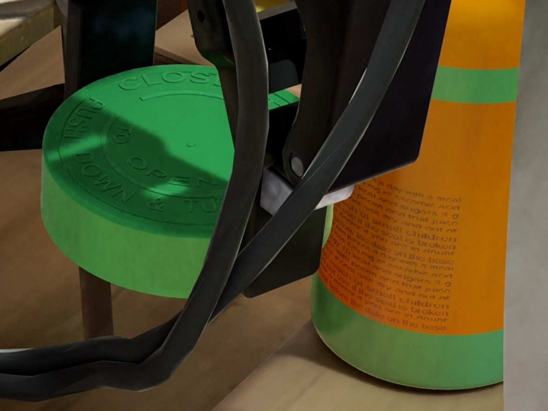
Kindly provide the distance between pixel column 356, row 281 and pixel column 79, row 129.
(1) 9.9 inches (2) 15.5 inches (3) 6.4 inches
1
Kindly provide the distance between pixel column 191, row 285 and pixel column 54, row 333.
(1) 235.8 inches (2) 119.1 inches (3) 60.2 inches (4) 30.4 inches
3
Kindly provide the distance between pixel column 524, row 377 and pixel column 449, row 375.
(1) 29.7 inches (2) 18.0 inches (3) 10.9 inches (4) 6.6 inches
3
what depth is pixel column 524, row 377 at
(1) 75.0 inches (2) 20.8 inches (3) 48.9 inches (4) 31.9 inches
2
